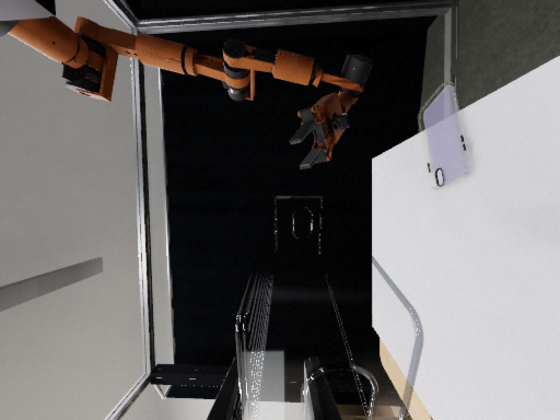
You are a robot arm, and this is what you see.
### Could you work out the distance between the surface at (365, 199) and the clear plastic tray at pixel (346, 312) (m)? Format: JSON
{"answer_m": 1.65}

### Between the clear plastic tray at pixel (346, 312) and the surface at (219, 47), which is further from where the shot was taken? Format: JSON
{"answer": "surface at (219, 47)"}

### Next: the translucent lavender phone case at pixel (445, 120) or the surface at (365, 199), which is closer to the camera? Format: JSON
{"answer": "translucent lavender phone case at pixel (445, 120)"}

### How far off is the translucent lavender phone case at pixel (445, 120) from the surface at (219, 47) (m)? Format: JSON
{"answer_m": 1.69}

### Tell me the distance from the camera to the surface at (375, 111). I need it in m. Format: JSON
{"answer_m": 1.52}

